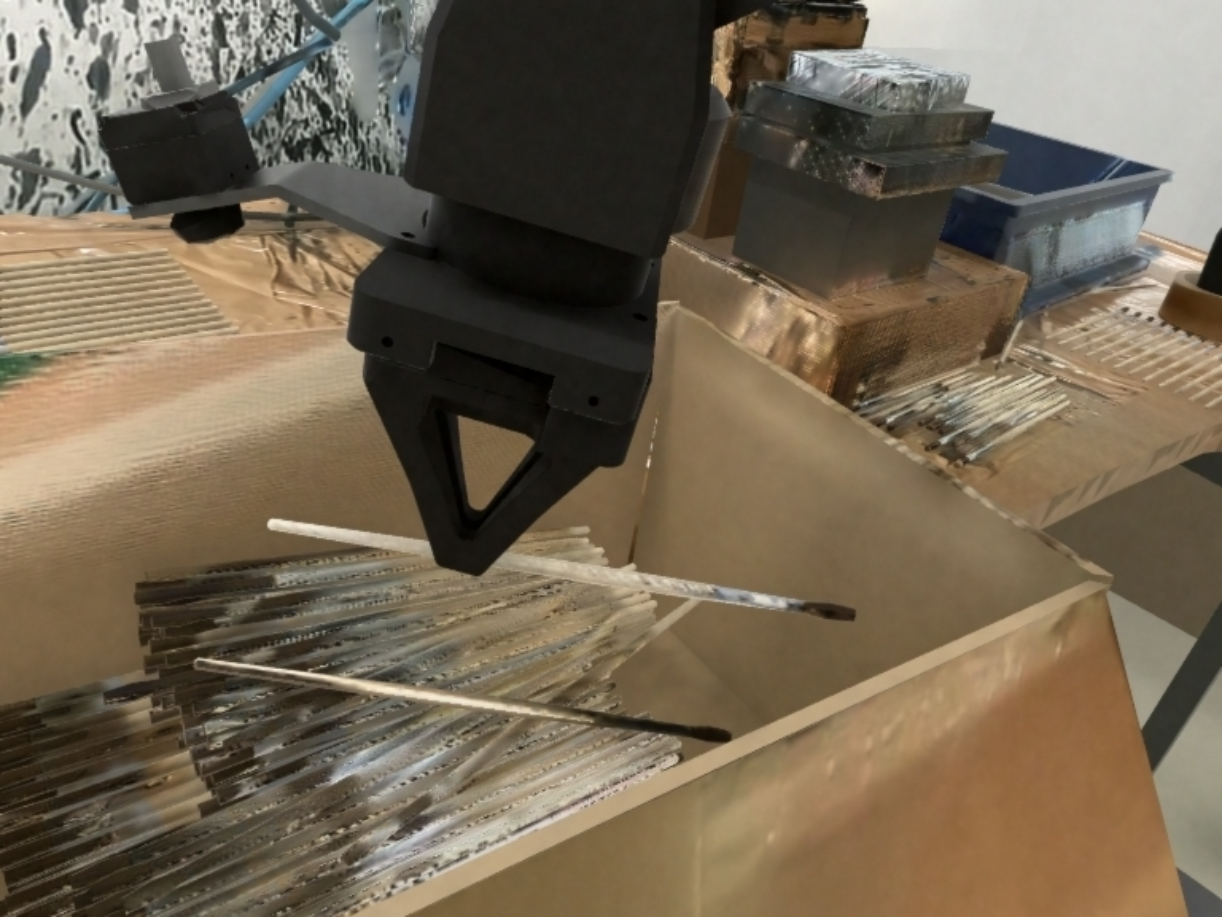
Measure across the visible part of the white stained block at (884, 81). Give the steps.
Real size ≈ 12.7 cm
Edge pixels: (789, 58), (964, 101)
Size in the image = √((964 − 789)² + (101 − 58)²) = 180 px
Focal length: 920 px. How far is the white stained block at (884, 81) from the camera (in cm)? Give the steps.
Distance = focal length × real size ÷ size in the image = 920 × 12.7 ÷ 180 = 64.9 cm
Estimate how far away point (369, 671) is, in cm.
32.4
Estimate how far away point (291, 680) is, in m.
0.289
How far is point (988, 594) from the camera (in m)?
0.289
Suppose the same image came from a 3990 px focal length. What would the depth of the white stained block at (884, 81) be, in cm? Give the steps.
Distance = focal length × real size ÷ size in the image = 3990 × 12.7 ÷ 180 = 281.5 cm
